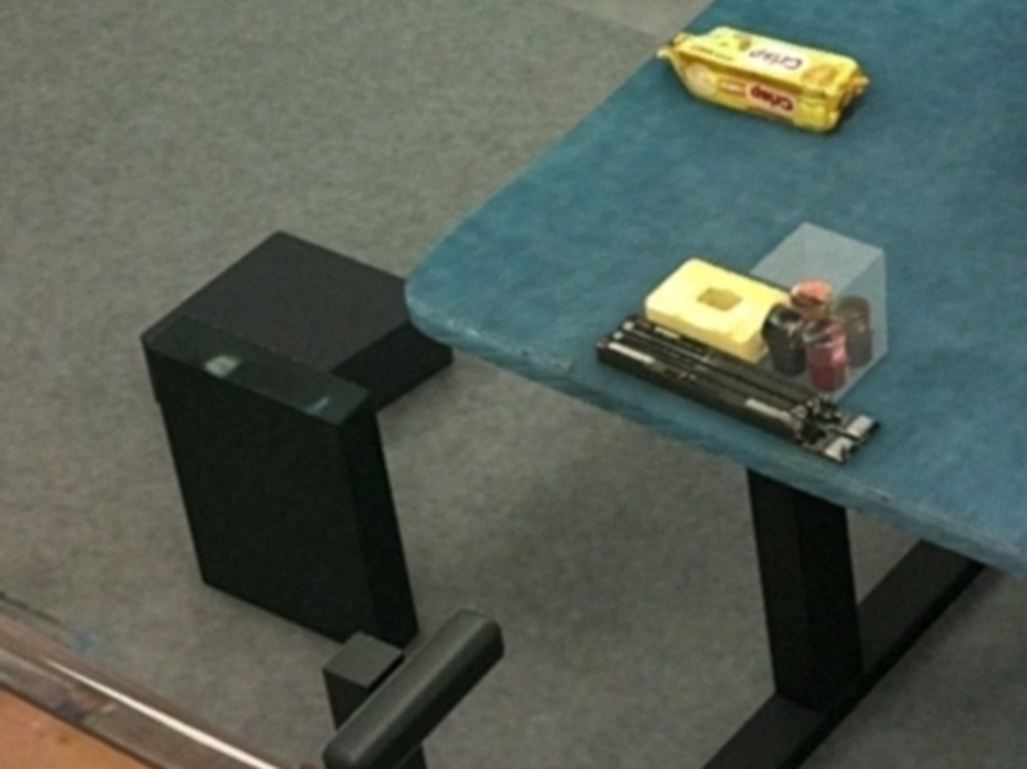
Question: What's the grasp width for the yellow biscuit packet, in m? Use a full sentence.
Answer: The true width of the yellow biscuit packet is 0.07 meters.

